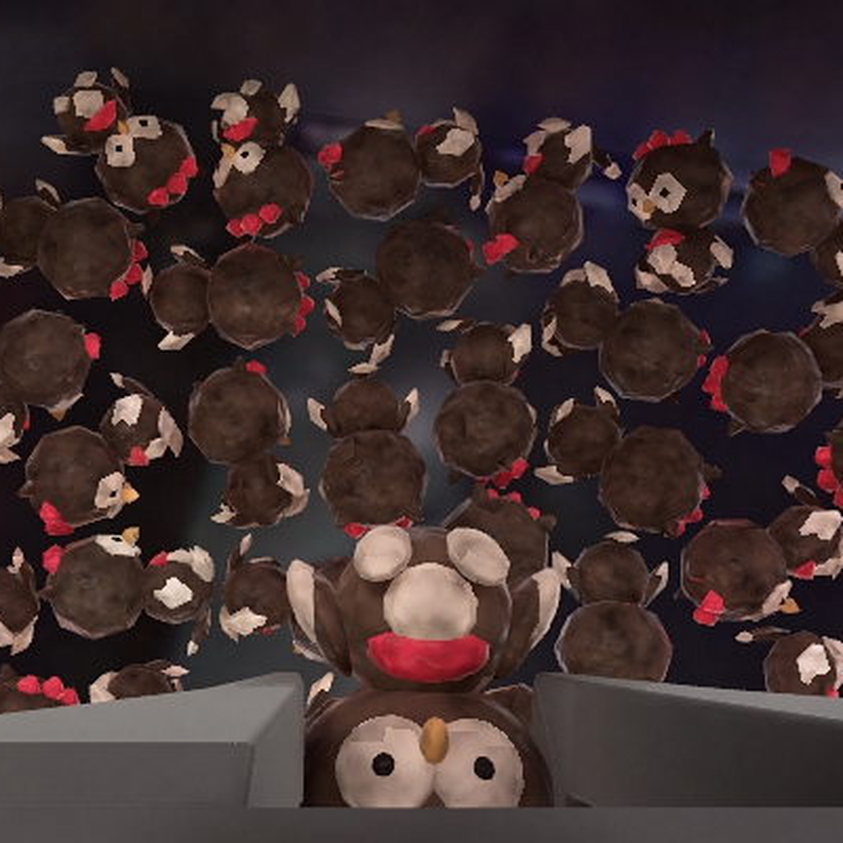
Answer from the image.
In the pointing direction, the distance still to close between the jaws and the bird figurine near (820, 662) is 126 mm.
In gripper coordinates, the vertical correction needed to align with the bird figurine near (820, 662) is 45 mm down.
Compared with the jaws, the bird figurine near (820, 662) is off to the right.
